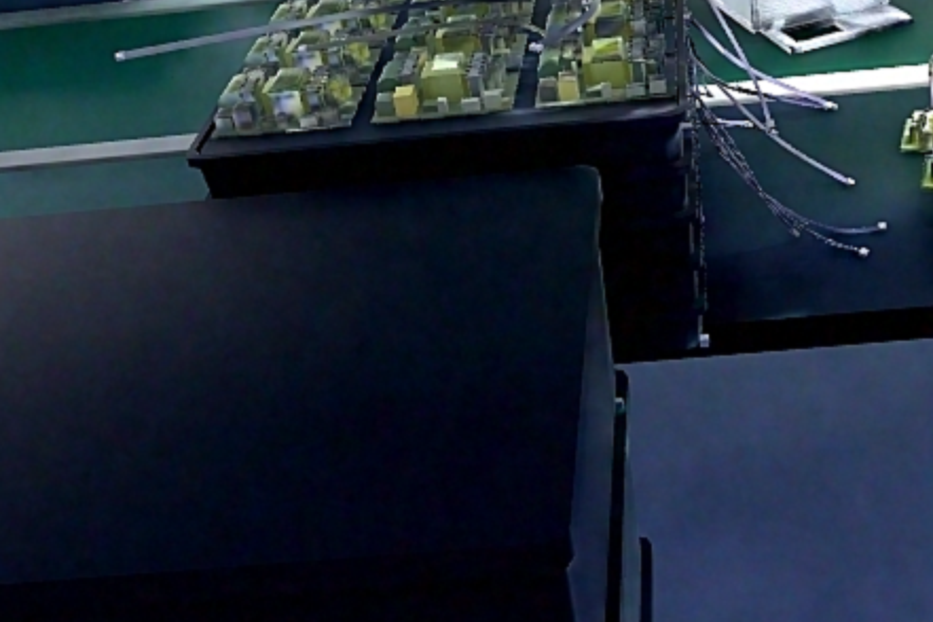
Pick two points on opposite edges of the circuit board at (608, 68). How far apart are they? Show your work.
True span ≈ 10.8 cm
Opposite edges: (537, 76), (674, 62)
Span in pixels = √((674 - 537)² + (76 - 62)²) = 138 px
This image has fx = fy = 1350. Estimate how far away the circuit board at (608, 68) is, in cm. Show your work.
Distance from the camera = focal length × true span / span in pixels = 1350 × 10.8 / 138 = 105.7 cm
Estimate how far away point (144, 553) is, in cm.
67.1
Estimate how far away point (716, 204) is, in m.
1.283
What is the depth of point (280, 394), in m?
0.774
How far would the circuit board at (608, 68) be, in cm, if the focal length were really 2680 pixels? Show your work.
Distance from the camera = focal length × true span / span in pixels = 2680 × 10.8 / 138 = 209.7 cm
